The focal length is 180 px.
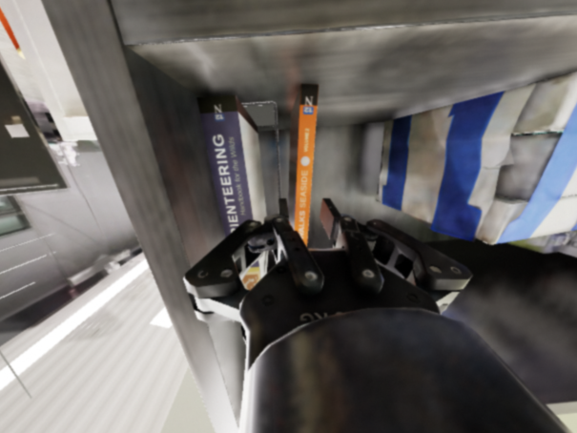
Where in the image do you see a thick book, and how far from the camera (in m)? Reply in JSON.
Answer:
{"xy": [234, 179], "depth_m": 0.172}

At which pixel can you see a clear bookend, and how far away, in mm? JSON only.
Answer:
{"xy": [259, 113], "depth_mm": 234}

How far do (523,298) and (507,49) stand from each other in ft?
1.491

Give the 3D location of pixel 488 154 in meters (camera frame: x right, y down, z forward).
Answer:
(0.246, -0.077, 0.226)

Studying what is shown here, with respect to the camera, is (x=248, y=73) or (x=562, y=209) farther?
(x=562, y=209)

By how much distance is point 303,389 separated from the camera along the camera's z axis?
0.108 ft

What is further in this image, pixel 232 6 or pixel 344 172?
pixel 344 172

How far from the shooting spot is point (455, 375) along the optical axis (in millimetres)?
30

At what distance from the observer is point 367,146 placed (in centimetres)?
45.0

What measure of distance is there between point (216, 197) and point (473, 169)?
330 mm

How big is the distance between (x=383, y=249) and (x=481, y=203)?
0.219 meters

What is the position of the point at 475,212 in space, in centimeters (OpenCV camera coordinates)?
(25.2, -0.6, 24.6)

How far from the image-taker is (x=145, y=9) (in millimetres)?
77

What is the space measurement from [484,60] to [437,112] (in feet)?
0.596

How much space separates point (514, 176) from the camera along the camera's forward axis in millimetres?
223

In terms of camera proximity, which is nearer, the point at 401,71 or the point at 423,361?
the point at 423,361

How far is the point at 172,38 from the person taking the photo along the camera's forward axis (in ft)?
0.265

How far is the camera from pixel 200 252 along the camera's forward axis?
136 mm

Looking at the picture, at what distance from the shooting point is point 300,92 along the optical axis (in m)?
0.147

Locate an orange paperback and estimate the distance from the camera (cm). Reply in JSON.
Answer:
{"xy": [300, 190], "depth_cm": 17.3}
